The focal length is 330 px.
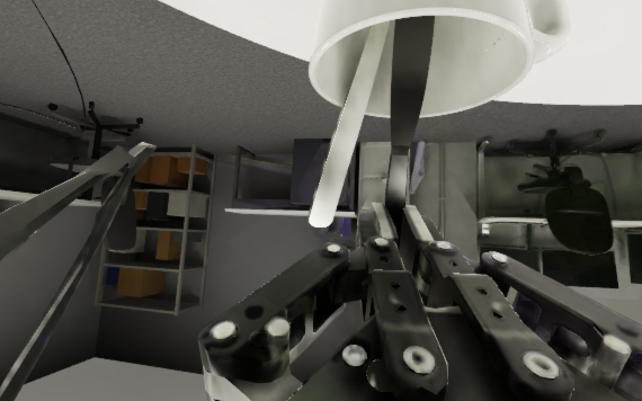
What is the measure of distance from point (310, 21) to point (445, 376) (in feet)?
0.91

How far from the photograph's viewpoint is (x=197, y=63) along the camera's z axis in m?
1.81

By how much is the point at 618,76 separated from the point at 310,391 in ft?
1.42

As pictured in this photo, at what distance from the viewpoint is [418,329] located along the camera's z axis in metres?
0.08

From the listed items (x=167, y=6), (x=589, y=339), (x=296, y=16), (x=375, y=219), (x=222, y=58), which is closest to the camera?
(x=589, y=339)

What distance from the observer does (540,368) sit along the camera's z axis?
2.56 inches

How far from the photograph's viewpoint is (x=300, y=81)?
76.92 inches

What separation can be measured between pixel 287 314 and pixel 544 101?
1.453ft

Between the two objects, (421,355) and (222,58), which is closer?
(421,355)

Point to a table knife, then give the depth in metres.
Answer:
(411, 63), 0.142 metres

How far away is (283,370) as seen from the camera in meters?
0.08

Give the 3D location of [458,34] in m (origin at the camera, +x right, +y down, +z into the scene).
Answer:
(0.070, -0.084, 0.161)

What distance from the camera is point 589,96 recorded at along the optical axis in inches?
14.58

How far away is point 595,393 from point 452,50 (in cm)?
15.2

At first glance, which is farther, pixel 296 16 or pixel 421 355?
pixel 296 16

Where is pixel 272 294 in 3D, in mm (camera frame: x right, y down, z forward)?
(-14, 27, 95)

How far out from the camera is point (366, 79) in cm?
16.4

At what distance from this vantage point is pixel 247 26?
0.28 metres
